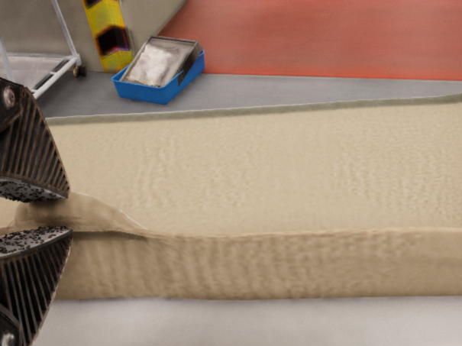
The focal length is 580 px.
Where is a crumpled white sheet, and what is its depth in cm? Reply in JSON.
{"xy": [150, 63], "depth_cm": 198.0}
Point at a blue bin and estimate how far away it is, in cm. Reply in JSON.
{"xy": [139, 89], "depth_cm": 194.4}
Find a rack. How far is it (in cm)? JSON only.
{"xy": [8, 63], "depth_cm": 173.8}
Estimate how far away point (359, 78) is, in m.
2.007
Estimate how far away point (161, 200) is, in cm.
27.0
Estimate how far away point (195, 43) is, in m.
2.008
